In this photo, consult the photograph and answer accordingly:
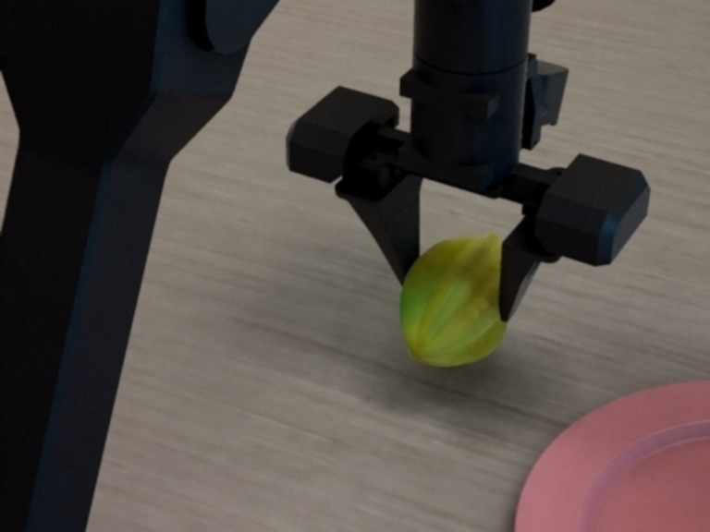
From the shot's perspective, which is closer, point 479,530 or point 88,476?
point 88,476

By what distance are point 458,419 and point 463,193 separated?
22.1cm

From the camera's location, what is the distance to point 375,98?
80.6 cm

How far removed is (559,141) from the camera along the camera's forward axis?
1.044 m

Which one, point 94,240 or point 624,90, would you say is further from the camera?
point 624,90

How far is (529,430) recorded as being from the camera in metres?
0.810

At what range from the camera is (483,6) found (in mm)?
691

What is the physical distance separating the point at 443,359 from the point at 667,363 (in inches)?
5.68

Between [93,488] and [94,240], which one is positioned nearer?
[94,240]

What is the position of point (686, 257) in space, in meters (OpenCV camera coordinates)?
(0.208, -0.006, 0.935)

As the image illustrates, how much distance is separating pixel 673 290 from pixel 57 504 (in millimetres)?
502

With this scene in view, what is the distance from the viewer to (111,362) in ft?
1.668

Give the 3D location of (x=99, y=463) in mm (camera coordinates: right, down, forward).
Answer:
(-90, 69, 522)

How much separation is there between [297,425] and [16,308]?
0.339 meters

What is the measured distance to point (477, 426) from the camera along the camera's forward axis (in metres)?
0.813

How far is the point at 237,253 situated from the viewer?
94.1 cm

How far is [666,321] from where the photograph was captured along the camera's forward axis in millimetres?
884
